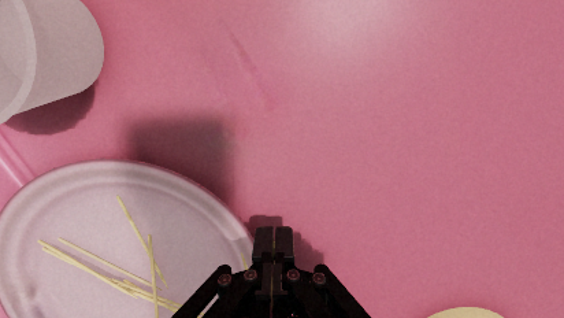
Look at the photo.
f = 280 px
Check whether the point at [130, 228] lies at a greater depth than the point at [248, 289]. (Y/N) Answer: Y
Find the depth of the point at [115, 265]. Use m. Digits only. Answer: 0.168
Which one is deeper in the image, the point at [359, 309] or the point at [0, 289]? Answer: point at [0, 289]
